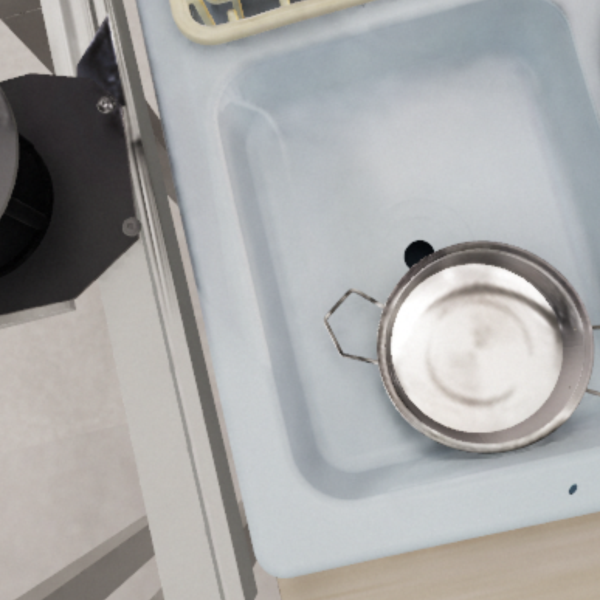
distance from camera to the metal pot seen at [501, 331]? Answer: I'd estimate 35.5 cm.
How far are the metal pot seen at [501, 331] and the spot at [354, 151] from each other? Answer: Around 12.2 cm, point to point.
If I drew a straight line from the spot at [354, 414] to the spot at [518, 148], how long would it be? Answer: I get 16.4 cm.
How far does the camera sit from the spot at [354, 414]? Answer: Roughly 36.9 cm from the viewpoint.
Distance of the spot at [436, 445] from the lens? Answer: 36.2 cm from the camera.
